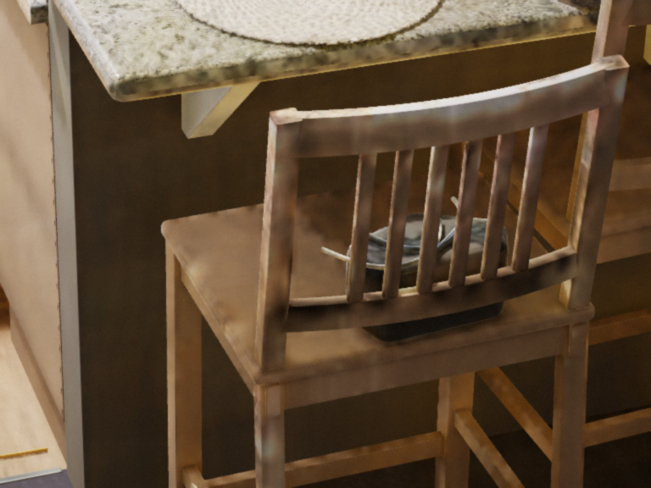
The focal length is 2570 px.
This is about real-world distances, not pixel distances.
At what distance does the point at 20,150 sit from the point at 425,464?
83.8 cm

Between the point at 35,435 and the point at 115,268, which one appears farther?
the point at 35,435

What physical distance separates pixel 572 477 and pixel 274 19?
0.748 meters

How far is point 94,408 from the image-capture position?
157.29 inches

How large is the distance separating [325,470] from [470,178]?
0.839m

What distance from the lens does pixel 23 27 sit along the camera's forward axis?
3934 mm

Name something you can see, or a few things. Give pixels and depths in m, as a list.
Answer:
- wooden chair (547, 300): 3.417 m

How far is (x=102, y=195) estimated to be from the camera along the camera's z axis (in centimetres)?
380.1

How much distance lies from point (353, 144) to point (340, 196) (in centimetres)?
57.4

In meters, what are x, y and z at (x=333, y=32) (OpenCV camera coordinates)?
(0.011, -0.281, 3.420)

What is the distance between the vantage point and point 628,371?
433.5 cm

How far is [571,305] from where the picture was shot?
3.396 metres

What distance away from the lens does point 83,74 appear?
12.089 ft

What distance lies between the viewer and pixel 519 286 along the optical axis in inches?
130.32

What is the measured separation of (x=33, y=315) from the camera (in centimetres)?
423.8

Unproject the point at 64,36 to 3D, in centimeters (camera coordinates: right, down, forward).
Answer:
(-37.2, -29.7, 367.0)

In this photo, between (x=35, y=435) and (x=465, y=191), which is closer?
(x=465, y=191)

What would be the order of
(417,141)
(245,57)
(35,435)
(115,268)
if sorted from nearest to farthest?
(417,141), (245,57), (115,268), (35,435)
